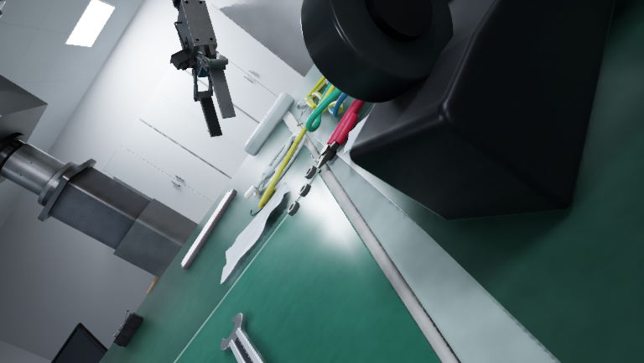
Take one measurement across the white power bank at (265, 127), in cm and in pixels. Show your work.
Physical span ≈ 14.8 cm
Opposite edges: (248, 152), (289, 94)
Apparent span = √((289 - 248)² + (152 - 94)²) = 71 px
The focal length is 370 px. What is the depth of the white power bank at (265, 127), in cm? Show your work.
Distance = focal length · physical span / apparent span = 370 · 14.8 / 71 = 77.1 cm
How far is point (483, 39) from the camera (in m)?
0.098
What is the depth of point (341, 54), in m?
0.100
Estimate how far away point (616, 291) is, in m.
0.084
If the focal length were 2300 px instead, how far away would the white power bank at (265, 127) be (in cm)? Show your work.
Distance = focal length · physical span / apparent span = 2300 · 14.8 / 71 = 479.4 cm
